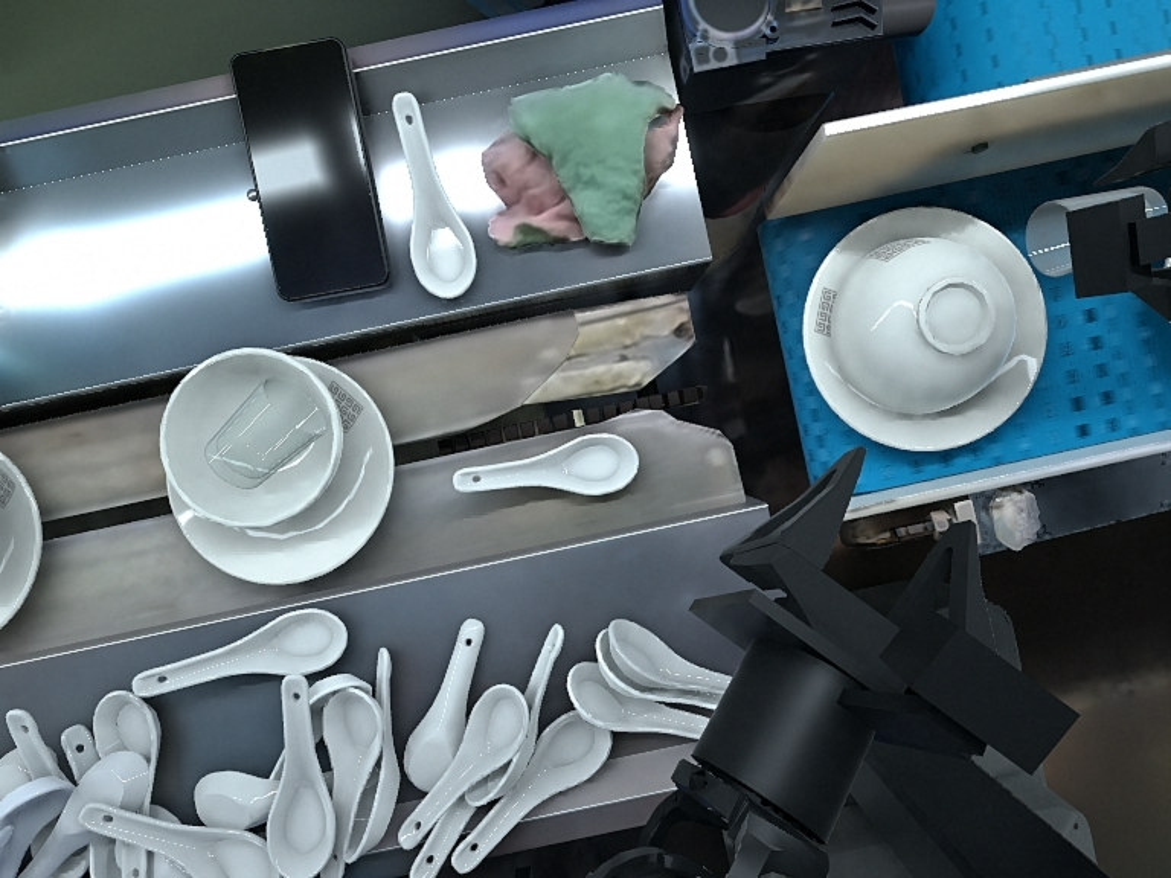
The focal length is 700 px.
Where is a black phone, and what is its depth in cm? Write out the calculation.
Position in the image: (308, 86)
Edge pixels: (286, 44), (336, 296)
Apparent size = √((336 − 286)² + (296 − 44)²) = 257 px
Real size ≈ 16.4 cm
Depth = focal length × real size ÷ apparent size = 700 × 16.4 ÷ 257 = 44.7 cm
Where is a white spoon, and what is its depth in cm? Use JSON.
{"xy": [650, 659], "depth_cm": 46.8}
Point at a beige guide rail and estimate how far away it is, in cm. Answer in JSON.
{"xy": [1097, 119], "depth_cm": 40.6}
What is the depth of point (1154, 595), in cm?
133.0
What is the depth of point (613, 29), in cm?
47.0
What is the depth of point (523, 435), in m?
0.525
